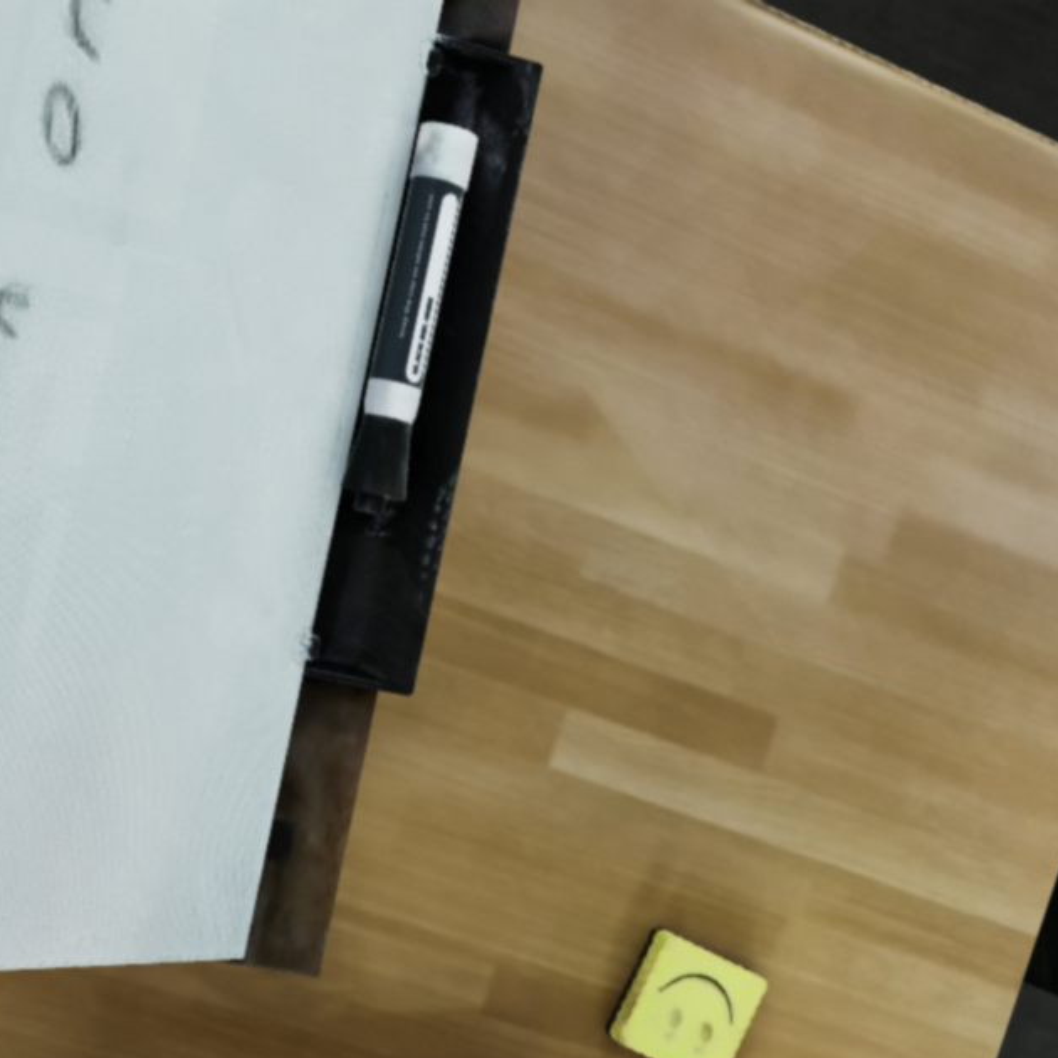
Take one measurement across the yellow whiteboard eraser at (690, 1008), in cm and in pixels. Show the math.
Real span ≈ 5.5 cm
Opposite edges: (628, 979), (744, 1034)
Apparent span = √((744 − 628)² + (1034 − 979)²) = 128 px
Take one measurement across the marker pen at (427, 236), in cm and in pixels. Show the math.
Real span ≈ 9.2 cm
Opposite edges: (391, 417), (450, 124)
Apparent span = √((450 − 391)² + (417 − 124)²) = 299 px
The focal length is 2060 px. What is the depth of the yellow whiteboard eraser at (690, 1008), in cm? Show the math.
Depth = focal length × real span ÷ apparent span = 2060 × 5.5 ÷ 128 = 88.5 cm
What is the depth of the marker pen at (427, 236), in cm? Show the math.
Depth = focal length × real span ÷ apparent span = 2060 × 9.2 ÷ 299 = 63.4 cm
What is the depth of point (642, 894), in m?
0.88
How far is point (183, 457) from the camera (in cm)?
56.6
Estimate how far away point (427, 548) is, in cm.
64.4
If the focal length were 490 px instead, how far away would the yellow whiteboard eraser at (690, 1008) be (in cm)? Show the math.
Depth = focal length × real span ÷ apparent span = 490 × 5.5 ÷ 128 = 21.1 cm
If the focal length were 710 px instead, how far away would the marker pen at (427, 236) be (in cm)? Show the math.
Depth = focal length × real span ÷ apparent span = 710 × 9.2 ÷ 299 = 21.8 cm
